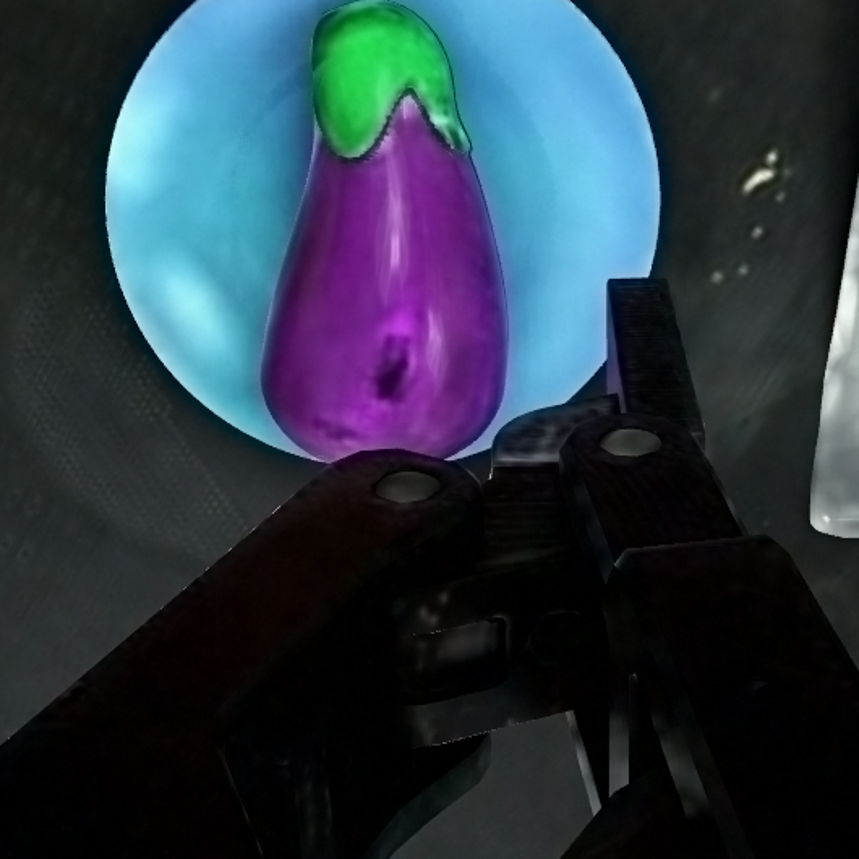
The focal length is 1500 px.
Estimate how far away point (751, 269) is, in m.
0.282
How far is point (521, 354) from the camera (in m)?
0.274
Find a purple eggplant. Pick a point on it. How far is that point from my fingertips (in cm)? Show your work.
Where the fingertips would meet: pixel (784, 356), depth ≈ 17.1 cm
Purple eggplant: pixel (368, 274), depth ≈ 23.4 cm
Ahead = object depth - fingertip depth = 23.4 - 17.1 = 6.3 cm
Right of the fingertips ≈ -5.4 cm
Down from the fingertips ≈ -0.8 cm
Distance = √(ahead² + right² + down²) = √(6.3² + (-5.4)² + (-0.8)²) = 8.3 cm
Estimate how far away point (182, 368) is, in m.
0.272
